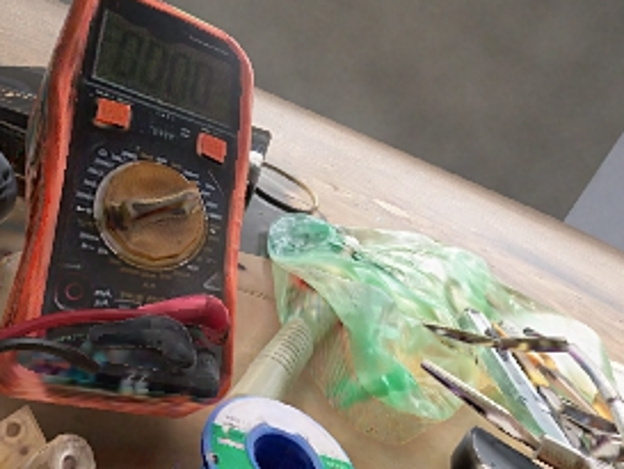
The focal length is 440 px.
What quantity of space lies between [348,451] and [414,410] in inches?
1.43

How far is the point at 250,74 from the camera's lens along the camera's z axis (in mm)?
222

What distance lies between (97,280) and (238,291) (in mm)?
164

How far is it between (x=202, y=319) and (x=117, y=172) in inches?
2.51

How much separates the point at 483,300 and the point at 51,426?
47.5 cm

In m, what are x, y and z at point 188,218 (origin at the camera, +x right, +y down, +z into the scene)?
(-0.049, -0.007, 0.169)

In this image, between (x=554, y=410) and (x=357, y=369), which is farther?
(x=554, y=410)

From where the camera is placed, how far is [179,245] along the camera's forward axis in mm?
163

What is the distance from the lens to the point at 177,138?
18.0 centimetres

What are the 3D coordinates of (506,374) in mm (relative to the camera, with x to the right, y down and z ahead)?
(140, 102, 361)

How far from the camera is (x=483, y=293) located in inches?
21.30

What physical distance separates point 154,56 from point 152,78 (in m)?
0.013

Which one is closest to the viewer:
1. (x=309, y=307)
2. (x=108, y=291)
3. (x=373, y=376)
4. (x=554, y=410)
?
(x=108, y=291)

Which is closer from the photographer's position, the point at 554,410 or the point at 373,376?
the point at 373,376

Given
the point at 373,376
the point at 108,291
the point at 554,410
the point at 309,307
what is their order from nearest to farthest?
the point at 108,291, the point at 373,376, the point at 309,307, the point at 554,410

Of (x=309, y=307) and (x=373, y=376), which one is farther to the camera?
(x=309, y=307)

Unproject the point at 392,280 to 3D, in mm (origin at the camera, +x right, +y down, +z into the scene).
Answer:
(64, 37, 396)

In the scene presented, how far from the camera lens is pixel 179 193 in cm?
16.4

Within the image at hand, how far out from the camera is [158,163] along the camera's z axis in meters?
0.168

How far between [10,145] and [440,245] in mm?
458

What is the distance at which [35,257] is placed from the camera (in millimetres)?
134

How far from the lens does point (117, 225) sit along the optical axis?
0.149m

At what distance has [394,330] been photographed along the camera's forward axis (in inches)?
9.29
